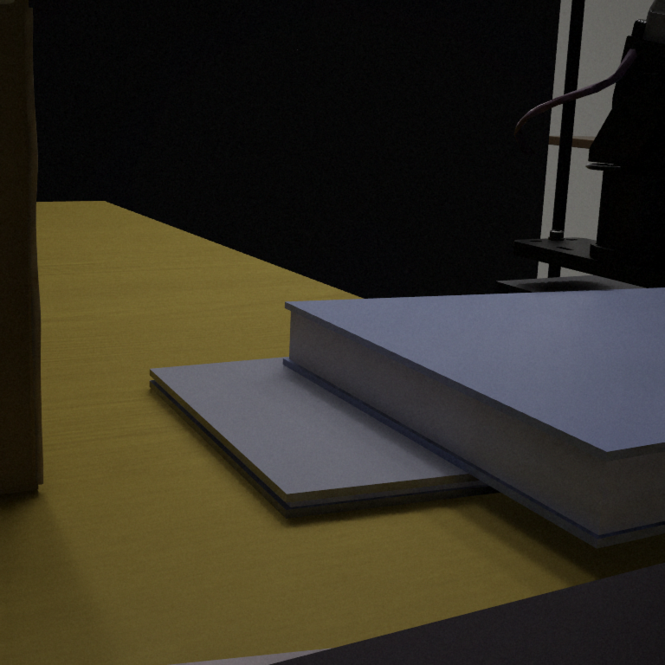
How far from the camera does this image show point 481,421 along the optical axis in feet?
1.221

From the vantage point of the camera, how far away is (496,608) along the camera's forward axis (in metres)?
0.206

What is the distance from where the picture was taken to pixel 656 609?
8.19 inches

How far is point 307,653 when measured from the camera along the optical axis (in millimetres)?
221

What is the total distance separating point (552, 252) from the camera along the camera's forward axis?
29.88 inches

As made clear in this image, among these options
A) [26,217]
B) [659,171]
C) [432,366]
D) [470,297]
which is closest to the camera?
[26,217]

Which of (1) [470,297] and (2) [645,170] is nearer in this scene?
(1) [470,297]

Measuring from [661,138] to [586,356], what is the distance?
0.295 metres

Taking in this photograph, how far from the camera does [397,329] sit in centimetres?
45.7

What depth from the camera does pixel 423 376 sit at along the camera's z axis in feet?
1.324

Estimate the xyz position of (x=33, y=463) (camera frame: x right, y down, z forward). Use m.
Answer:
(-0.101, 0.044, 0.367)

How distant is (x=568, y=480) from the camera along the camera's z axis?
1.093ft

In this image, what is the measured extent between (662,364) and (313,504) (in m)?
0.152

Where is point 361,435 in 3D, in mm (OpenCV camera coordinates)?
(11, 39, 413)

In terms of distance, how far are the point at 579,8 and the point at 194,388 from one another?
176.7 cm

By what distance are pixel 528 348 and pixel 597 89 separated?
29.9 centimetres

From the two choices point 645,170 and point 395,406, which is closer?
point 395,406

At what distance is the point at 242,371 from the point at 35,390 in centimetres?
14.7

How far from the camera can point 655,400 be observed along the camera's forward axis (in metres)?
0.369

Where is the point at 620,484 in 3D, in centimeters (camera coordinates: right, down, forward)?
(8.5, 4.5, 32.2)

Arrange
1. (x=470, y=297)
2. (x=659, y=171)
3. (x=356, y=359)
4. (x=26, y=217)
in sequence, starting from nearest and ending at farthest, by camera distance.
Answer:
1. (x=26, y=217)
2. (x=356, y=359)
3. (x=470, y=297)
4. (x=659, y=171)

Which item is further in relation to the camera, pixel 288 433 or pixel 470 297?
pixel 470 297

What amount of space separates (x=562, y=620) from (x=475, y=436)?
17.5 centimetres
